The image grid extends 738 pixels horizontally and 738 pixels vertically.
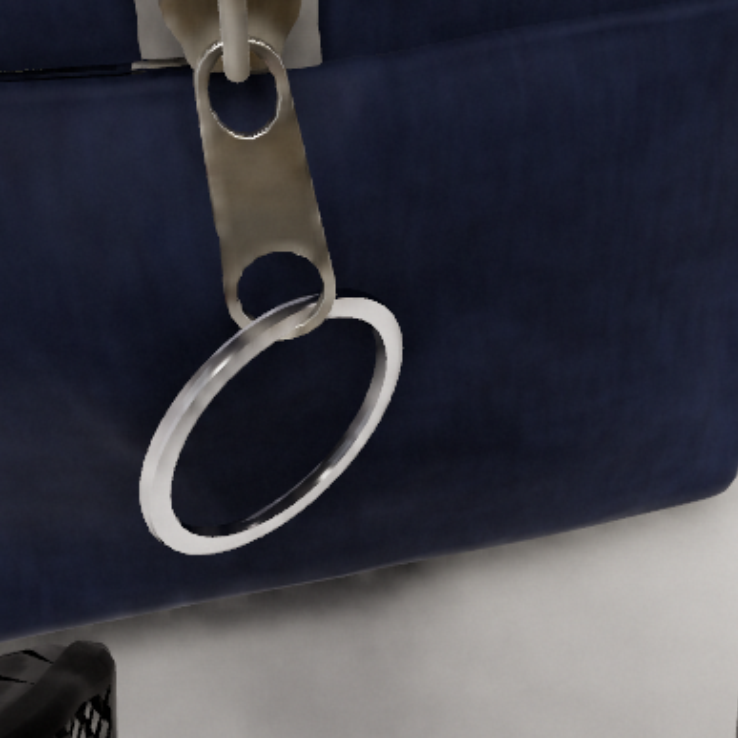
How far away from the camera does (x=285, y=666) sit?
159 mm

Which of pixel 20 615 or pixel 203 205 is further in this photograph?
pixel 20 615

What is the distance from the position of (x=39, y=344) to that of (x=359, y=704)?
7.7 cm

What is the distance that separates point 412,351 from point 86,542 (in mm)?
46

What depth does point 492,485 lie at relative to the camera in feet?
0.47

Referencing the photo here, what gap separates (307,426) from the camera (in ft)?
0.40

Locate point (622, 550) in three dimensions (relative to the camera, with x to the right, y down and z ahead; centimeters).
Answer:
(3.7, 2.6, 16.9)

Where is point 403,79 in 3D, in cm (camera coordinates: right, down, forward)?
(0.3, -2.4, 9.6)

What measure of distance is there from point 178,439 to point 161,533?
0.01 m

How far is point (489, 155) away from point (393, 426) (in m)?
0.04

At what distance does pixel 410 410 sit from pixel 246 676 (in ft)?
0.17

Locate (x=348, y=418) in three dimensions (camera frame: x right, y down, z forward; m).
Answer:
(-0.002, 0.005, 0.124)

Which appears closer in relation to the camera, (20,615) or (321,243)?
(321,243)

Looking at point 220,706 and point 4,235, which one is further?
point 220,706

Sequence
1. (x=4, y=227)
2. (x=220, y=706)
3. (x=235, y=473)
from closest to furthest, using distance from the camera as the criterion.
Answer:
(x=4, y=227) < (x=235, y=473) < (x=220, y=706)

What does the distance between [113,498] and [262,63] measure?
5.4 centimetres

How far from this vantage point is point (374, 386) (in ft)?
0.39

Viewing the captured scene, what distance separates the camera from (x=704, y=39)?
109 mm

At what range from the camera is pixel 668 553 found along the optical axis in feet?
0.55

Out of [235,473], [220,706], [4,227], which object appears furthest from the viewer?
[220,706]

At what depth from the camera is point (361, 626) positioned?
162 millimetres

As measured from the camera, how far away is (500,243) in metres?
0.11

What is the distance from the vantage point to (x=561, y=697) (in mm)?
154
